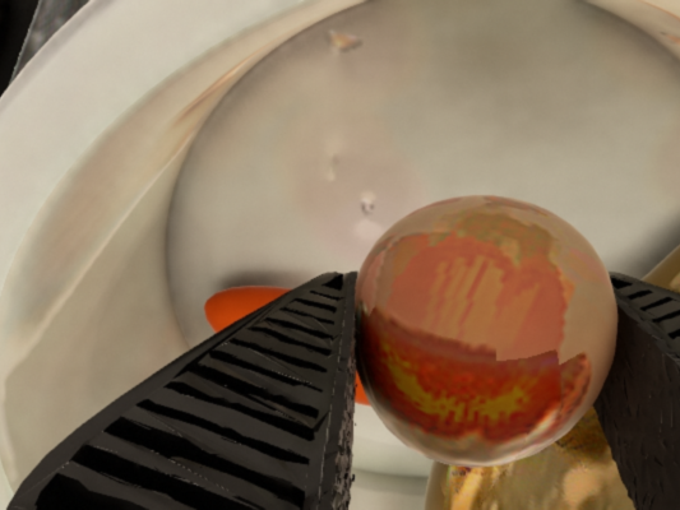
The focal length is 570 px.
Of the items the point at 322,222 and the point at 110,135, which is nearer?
the point at 110,135

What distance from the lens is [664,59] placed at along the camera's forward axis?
167mm

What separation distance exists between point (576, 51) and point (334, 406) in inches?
5.96

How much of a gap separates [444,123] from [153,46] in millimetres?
113

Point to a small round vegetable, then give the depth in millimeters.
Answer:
(448,352), 65 millimeters

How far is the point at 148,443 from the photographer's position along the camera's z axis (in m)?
0.056

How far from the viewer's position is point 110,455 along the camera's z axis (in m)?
0.053

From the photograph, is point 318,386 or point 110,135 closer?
point 318,386

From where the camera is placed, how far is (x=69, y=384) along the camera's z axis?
6.09 inches

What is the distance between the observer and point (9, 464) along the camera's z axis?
134 millimetres

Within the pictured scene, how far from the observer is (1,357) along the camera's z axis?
0.120 meters

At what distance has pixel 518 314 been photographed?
6.4cm

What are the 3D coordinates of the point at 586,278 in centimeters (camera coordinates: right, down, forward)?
(3.0, 0.3, 6.8)

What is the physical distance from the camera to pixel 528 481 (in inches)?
6.77

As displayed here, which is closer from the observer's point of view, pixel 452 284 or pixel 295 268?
pixel 452 284

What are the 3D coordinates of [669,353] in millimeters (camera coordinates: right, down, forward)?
(37, 11, 64)

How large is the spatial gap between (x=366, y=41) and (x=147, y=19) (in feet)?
0.319

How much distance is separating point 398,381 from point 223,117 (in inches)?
5.23
